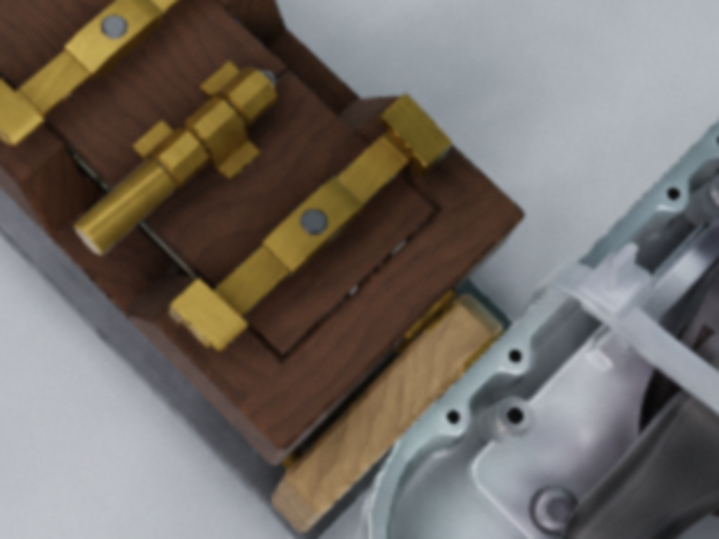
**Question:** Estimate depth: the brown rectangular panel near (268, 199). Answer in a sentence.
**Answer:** The scene depth at the brown rectangular panel near (268, 199) is 0.383 m.

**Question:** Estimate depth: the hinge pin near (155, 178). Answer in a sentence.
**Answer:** The scene depth at the hinge pin near (155, 178) is 0.369 m.

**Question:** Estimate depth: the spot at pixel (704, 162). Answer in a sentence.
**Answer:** The scene depth at the spot at pixel (704, 162) is 0.190 m.

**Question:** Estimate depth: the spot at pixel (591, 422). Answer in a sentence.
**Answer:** The scene depth at the spot at pixel (591, 422) is 0.185 m.

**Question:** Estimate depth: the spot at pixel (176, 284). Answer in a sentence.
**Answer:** The scene depth at the spot at pixel (176, 284) is 0.381 m.

